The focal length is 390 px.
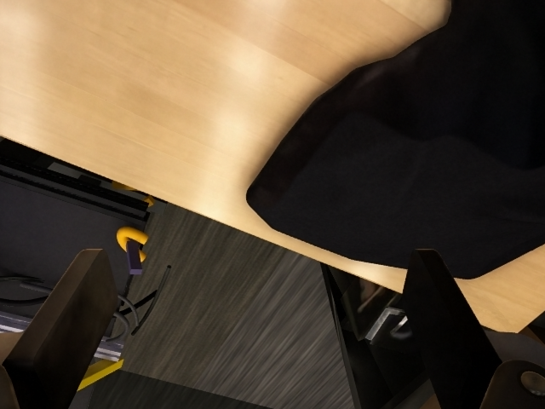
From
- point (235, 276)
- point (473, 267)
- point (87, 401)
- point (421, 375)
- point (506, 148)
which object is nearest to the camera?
point (506, 148)

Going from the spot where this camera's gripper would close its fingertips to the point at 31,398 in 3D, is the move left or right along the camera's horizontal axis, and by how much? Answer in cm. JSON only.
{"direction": "left", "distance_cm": 4.4}

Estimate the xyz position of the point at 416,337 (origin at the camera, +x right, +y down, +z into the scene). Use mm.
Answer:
(39, 36, 105)

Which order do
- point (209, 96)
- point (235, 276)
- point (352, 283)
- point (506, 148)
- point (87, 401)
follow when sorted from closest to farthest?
point (506, 148), point (209, 96), point (87, 401), point (352, 283), point (235, 276)

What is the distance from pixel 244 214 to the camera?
429 millimetres

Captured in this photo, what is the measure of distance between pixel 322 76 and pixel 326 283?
1.403m

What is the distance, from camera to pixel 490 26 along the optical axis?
29.0 cm

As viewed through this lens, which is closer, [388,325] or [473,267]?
[473,267]

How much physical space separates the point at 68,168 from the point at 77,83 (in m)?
1.209

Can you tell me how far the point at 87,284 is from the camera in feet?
0.320

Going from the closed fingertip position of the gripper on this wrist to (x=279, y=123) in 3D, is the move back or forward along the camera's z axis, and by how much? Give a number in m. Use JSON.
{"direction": "forward", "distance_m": 0.251}

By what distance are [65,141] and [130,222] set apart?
18.6cm

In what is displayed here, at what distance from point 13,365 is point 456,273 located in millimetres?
484

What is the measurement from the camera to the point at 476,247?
418mm

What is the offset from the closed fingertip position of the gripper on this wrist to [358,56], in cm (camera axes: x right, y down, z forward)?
(8.0, -14.6, 22.2)

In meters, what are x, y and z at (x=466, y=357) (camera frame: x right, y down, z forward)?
(0.039, 0.031, 0.078)

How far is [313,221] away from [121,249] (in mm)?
312

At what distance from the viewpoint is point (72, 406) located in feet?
2.467

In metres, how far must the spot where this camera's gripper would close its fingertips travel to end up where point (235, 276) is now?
1.758

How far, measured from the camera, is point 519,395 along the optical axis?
66 mm

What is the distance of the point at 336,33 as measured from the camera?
0.335 meters

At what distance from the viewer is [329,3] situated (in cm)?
32.3

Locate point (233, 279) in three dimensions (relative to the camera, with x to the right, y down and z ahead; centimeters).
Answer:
(-18.5, 36.1, 185.4)

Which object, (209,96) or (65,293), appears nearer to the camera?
(65,293)

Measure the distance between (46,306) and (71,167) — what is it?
150.7cm

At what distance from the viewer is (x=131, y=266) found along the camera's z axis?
48.6 centimetres

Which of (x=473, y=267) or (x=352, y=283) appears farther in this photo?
(x=352, y=283)
